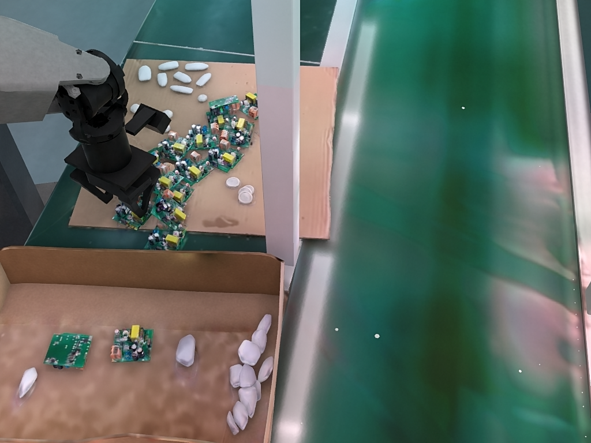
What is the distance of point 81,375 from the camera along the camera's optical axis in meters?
0.827

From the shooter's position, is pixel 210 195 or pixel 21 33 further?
pixel 210 195

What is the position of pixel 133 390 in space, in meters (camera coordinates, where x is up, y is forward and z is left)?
(-0.204, 0.815, 0.196)

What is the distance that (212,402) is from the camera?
31.68 inches

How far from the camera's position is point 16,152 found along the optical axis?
1.307 meters

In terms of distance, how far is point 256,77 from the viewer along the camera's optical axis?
67.1 centimetres

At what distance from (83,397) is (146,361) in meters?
0.084

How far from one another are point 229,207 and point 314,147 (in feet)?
0.570

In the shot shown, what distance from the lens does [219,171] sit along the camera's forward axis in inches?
40.71

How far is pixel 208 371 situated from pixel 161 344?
7.1 centimetres

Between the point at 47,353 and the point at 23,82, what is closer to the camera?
the point at 23,82

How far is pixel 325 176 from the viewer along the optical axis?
3.363 ft

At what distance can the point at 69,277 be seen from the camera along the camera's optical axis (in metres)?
0.897

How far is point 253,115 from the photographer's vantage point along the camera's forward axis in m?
1.097

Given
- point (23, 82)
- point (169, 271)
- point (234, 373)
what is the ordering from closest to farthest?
point (23, 82) → point (234, 373) → point (169, 271)

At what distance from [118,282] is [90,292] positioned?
39 millimetres

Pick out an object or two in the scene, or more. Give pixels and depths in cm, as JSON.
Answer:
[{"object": "white frame bar", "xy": [277, 192], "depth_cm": 80.6}, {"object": "green circuit board", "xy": [174, 213], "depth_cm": 95.1}]

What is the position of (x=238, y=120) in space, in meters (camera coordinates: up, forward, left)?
(0.165, 1.103, 0.094)
